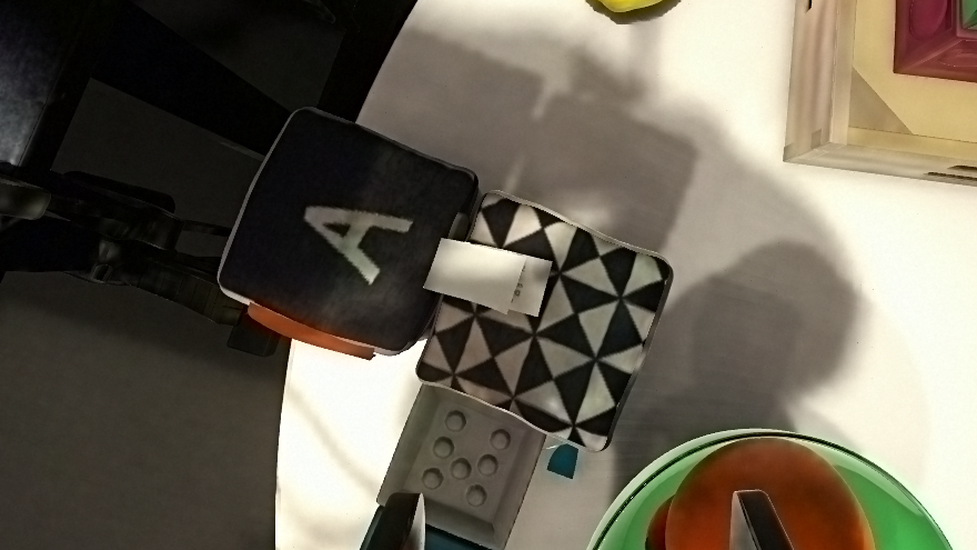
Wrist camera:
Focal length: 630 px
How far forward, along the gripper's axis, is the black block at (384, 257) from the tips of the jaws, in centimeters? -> around 9.5 centimeters
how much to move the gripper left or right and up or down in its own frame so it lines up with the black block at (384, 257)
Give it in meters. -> 0.071 meters left, 0.033 meters up
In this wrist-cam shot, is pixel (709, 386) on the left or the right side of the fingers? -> right
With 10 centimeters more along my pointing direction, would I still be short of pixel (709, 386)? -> yes
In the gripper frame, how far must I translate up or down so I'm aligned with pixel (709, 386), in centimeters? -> 5.4 centimeters down
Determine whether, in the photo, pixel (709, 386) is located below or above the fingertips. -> above
